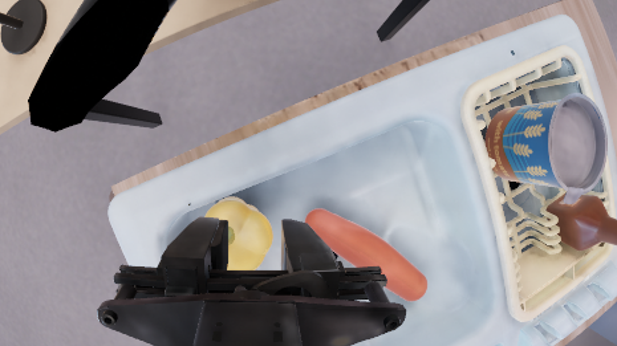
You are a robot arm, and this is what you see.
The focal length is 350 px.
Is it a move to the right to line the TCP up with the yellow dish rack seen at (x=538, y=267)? Yes.
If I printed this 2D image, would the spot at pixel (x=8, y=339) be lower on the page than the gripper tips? Yes.
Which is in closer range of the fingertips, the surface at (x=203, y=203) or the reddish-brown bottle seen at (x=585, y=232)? The surface at (x=203, y=203).
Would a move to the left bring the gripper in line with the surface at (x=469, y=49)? No.
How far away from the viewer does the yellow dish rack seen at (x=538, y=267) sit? Approx. 8in.
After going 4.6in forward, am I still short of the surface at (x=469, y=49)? No.
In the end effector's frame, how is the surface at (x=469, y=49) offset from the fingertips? 6in to the right, 4in up and 2in forward.
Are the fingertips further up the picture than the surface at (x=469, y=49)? No.
